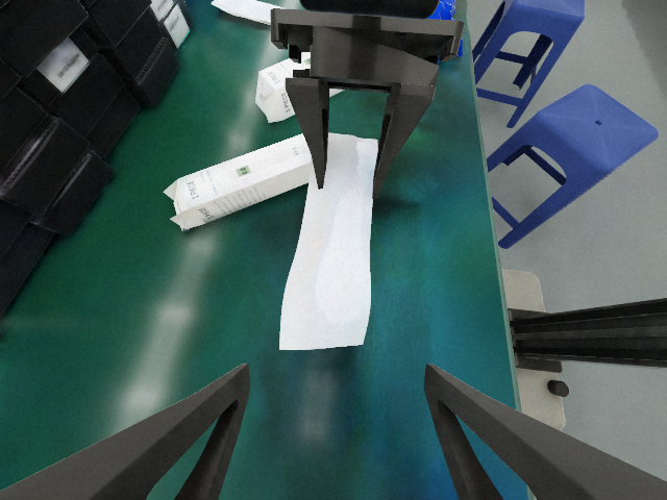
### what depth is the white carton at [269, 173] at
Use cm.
About 27.0 centimetres

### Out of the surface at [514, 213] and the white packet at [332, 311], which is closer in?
The white packet at [332, 311]

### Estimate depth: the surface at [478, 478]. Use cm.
About 8.4 centimetres

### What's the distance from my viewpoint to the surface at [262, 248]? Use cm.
About 28.3 centimetres

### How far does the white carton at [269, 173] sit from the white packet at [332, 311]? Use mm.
About 184 millimetres

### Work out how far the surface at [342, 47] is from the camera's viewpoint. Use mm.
About 132 millimetres

